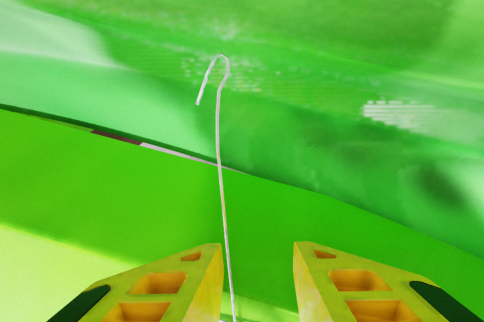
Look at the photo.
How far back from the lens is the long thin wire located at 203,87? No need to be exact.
9 cm.

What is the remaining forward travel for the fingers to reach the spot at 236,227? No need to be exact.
5 cm.

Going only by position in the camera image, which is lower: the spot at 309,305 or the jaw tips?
The spot at 309,305.

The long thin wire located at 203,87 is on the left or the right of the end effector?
Left.

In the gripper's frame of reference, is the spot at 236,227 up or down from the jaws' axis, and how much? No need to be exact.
Down 3 cm.

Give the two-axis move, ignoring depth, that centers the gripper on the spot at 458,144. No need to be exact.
Right 11 cm, up 1 cm.

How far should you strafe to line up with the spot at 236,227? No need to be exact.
Left 1 cm.

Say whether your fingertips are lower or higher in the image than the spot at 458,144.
Lower.

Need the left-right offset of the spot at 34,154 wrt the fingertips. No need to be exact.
Left 14 cm.

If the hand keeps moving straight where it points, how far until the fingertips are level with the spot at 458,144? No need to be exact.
7 cm.

